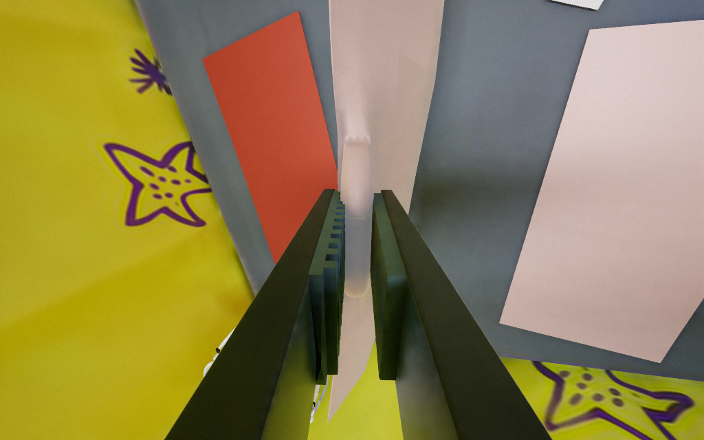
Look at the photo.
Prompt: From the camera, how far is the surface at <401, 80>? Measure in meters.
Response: Somewhere near 0.096 meters.

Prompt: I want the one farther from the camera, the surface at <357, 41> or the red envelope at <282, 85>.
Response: The farther one is the red envelope at <282, 85>.

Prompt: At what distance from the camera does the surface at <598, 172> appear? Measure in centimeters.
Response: Somewhere near 16.4 centimeters.

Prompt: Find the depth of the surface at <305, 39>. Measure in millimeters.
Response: Somewhere near 196 millimeters.

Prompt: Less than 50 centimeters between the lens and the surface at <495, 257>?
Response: Yes

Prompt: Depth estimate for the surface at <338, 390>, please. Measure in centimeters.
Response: Estimated at 12.3 centimeters.

